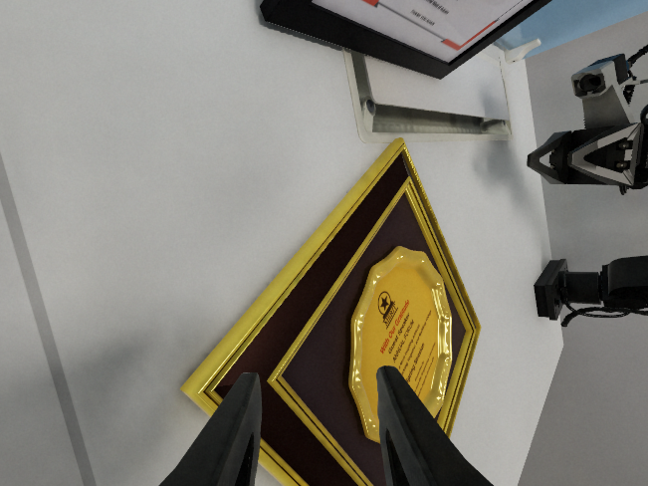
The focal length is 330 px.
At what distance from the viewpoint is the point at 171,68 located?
15.2cm

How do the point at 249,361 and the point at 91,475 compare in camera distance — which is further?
the point at 249,361

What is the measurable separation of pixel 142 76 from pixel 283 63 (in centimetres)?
9.3

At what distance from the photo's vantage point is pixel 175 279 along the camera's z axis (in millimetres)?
150

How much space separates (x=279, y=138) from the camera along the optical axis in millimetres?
199

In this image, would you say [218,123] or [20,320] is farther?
[218,123]

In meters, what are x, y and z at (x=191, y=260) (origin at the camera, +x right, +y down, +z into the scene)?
(-0.064, 0.008, 0.156)

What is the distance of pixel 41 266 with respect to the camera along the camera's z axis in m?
0.115

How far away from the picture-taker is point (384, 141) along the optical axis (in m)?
0.284

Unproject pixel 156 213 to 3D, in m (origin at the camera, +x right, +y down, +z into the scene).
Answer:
(-0.076, -0.013, 0.145)

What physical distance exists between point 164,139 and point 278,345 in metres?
0.118

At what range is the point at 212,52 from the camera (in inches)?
6.63

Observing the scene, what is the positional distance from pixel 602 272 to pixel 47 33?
33.05 inches

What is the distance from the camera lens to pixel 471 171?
0.438 meters

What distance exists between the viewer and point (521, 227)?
60.3 cm

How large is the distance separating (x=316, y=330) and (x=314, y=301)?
0.73 inches

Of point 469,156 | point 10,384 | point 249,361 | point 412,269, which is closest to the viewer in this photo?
point 10,384
